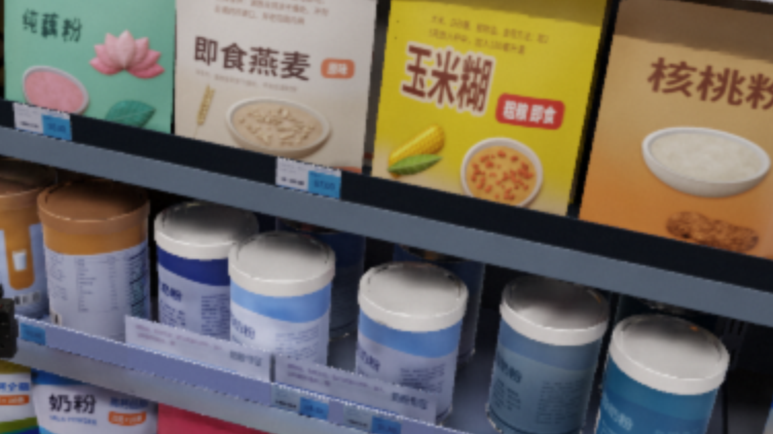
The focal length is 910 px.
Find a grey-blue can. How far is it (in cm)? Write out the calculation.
Location: (533, 408)
Endpoints: (495, 352), (593, 374)
Apparent size = √((593 - 495)² + (374 - 352)²) = 100 px
Real size ≈ 11.9 cm
Depth = focal length · real size / apparent size = 910 · 11.9 / 100 = 108.3 cm
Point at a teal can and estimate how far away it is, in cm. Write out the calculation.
Location: (673, 385)
Endpoints: (604, 384), (711, 412)
Apparent size = √((711 - 604)² + (412 - 384)²) = 111 px
Real size ≈ 12.0 cm
Depth = focal length · real size / apparent size = 910 · 12.0 / 111 = 98.4 cm
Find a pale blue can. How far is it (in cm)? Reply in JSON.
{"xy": [276, 295], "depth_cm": 107.7}
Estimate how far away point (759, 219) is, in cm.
90.5
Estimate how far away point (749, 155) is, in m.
0.89
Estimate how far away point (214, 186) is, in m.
1.02
